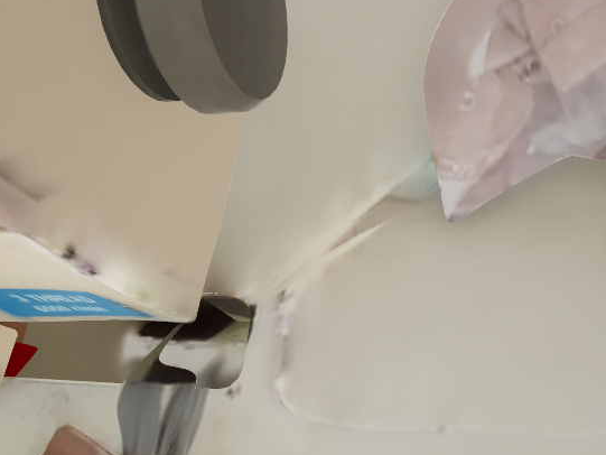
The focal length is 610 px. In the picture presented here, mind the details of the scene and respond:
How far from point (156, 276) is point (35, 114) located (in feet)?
0.21

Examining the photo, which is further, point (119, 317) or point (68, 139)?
point (119, 317)

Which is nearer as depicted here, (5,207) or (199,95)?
(5,207)

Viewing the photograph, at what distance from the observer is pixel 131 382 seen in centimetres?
22.1

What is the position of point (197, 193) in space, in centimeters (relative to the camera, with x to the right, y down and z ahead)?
(-3.5, -1.1, 20.7)

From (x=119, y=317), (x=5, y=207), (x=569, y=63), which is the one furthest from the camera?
(x=119, y=317)

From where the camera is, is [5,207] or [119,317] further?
[119,317]

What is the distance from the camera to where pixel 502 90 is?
0.595 ft

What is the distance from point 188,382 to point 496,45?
14.9 cm

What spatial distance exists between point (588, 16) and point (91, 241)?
13.9cm

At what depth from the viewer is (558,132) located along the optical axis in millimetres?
177

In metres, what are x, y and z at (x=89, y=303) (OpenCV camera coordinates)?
(-0.068, 0.024, 0.200)

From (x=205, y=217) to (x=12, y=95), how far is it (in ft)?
0.28

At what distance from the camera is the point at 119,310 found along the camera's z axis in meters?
0.21

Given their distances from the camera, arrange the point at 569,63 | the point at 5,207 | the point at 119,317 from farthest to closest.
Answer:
the point at 119,317, the point at 569,63, the point at 5,207

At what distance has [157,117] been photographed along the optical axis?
0.18 metres

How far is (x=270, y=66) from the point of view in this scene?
0.18 meters

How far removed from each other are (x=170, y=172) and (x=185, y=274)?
0.113 ft

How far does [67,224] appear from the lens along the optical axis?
147mm

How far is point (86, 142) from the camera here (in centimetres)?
15.5

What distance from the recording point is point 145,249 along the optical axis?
0.18 m

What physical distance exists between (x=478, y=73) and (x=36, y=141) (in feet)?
0.41

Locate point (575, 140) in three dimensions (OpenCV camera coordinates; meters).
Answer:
(0.080, -0.025, 0.175)
